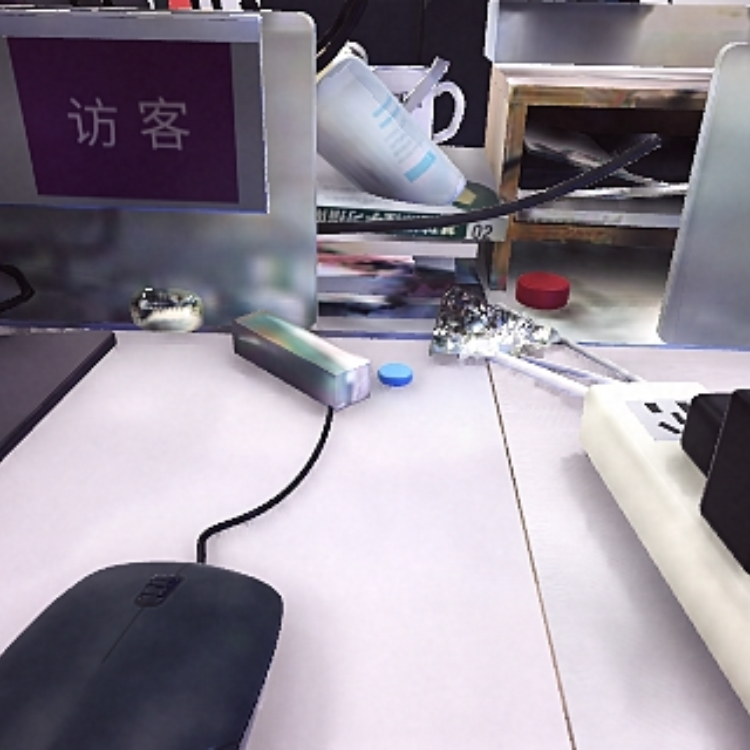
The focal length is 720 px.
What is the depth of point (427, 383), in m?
0.367
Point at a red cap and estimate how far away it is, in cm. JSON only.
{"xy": [533, 289], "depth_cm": 45.0}
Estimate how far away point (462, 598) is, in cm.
23.4
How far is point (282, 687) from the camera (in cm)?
20.2
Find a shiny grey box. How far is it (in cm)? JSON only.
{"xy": [301, 366], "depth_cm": 34.6}
